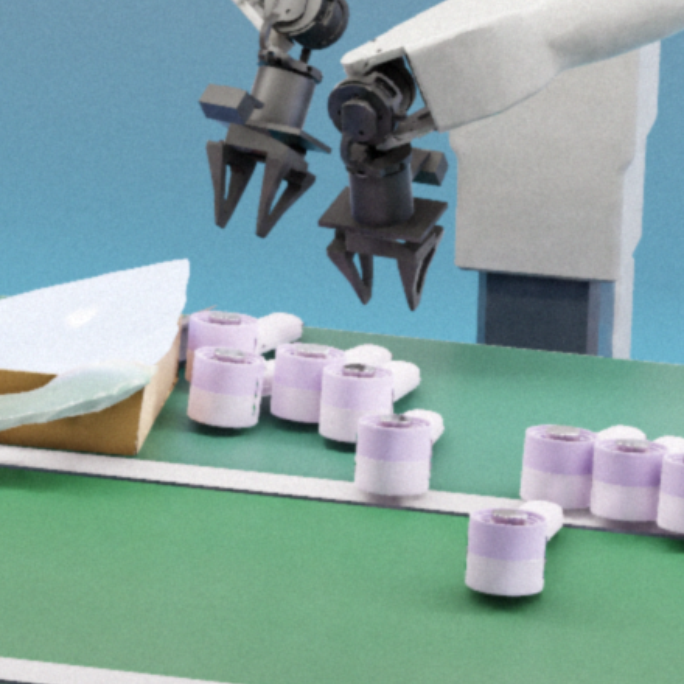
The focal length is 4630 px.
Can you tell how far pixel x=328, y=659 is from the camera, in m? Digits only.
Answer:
3.64
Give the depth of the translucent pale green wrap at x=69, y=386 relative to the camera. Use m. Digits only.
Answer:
4.01
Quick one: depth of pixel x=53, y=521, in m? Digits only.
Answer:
3.91
